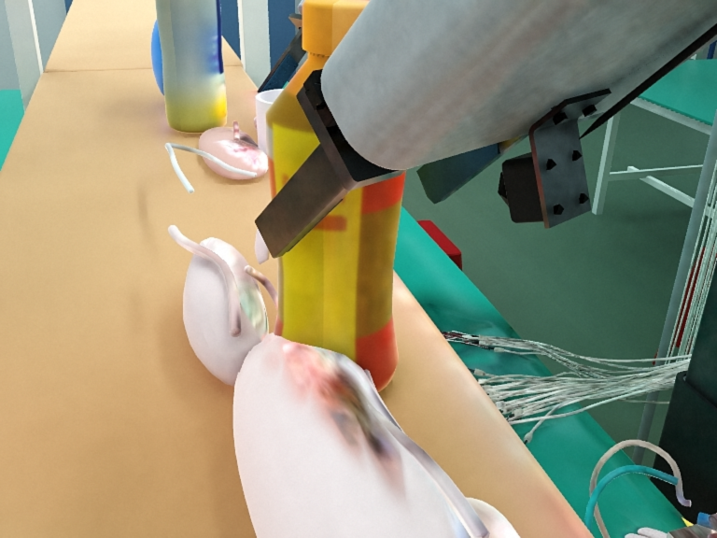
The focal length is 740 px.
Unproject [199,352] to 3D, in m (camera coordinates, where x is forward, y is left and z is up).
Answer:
(0.406, 0.088, -0.046)

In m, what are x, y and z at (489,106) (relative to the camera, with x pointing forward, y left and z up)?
(0.209, -0.037, 0.046)

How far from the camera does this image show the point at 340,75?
0.22m

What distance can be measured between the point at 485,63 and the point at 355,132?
0.05 m

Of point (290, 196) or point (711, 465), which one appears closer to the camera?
point (290, 196)

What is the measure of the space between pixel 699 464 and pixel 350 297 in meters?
0.81

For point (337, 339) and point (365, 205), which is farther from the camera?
point (337, 339)

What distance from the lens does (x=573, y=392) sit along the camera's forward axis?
3.823ft

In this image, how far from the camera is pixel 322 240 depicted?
1.145ft

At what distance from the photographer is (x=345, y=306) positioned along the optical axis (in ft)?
1.20

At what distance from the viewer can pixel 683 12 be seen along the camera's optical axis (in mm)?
214

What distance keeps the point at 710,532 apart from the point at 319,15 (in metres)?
0.64

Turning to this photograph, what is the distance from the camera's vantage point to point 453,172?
370 millimetres

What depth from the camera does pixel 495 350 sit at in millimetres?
1274

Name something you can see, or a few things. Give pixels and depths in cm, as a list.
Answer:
- big bottle (185, 39): 78.6 cm

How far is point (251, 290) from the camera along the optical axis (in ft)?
1.44

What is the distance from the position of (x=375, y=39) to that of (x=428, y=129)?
1.14 inches

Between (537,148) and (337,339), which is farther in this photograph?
(337,339)
